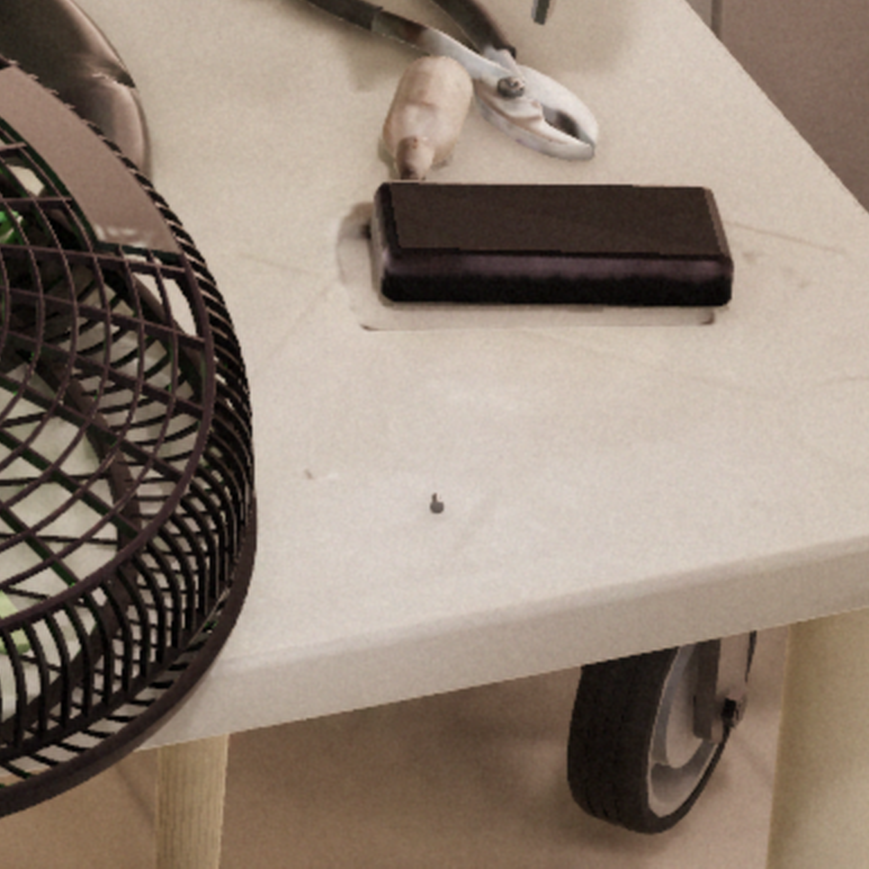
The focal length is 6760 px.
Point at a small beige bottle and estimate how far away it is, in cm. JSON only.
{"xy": [440, 111], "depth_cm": 289.7}
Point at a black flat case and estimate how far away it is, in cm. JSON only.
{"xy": [543, 248], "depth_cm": 280.8}
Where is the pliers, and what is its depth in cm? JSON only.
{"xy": [521, 104], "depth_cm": 294.6}
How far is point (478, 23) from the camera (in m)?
2.999
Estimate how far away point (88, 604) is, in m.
2.505
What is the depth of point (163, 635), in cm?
253.8
